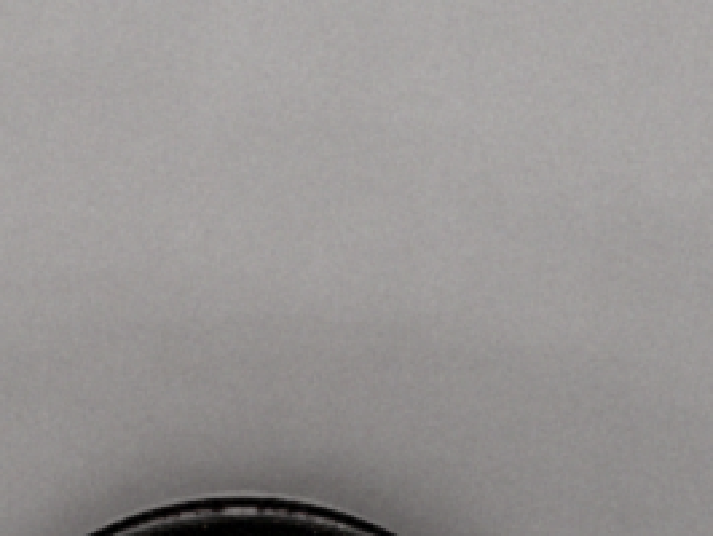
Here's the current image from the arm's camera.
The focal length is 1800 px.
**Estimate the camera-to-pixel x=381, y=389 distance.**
approx. 15.3 cm

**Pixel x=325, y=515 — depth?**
approx. 14.4 cm

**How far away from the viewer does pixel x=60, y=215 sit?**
approx. 15.3 cm

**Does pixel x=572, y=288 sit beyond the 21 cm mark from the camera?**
no

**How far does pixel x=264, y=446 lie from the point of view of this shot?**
approx. 15.2 cm

